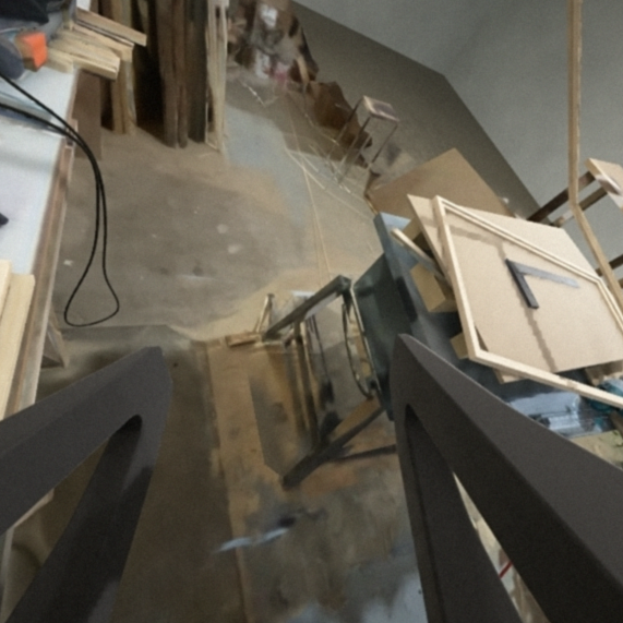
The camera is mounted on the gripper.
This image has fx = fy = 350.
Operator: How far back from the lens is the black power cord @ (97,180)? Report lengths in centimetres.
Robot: ~65.6 centimetres.
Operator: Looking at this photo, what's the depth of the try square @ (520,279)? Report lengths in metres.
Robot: ~0.793 metres.
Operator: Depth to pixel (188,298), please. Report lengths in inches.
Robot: ~57.8 inches.
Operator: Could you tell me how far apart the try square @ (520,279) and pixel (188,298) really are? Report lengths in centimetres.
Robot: ~119.2 centimetres.
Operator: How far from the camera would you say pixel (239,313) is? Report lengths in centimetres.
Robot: ~153.7 centimetres.
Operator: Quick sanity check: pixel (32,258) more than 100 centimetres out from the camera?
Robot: No.
